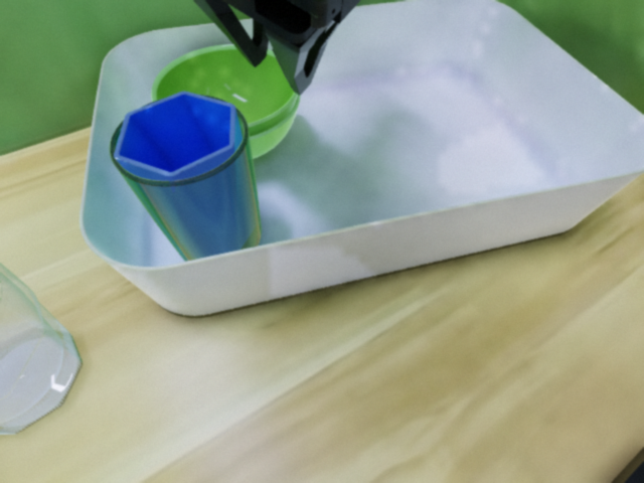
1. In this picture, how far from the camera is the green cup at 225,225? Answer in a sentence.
The camera is separated from the green cup at 225,225 by 218 mm.
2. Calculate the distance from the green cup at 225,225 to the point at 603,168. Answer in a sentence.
Measured in 3D, the distance from the green cup at 225,225 to the point at 603,168 is 292 mm.
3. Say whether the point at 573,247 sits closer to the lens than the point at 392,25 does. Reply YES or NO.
YES
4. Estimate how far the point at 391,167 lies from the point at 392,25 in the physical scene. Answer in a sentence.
The segment joining the point at 392,25 and the point at 391,167 has a length of 159 mm.
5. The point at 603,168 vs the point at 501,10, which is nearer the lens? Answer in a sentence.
Of the point at 501,10 and the point at 603,168, the one nearer the lens is the point at 603,168.
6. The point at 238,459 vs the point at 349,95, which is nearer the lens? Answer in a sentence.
Comparing how far the point at 238,459 and the point at 349,95 are from the camera, the nearer is the point at 238,459.
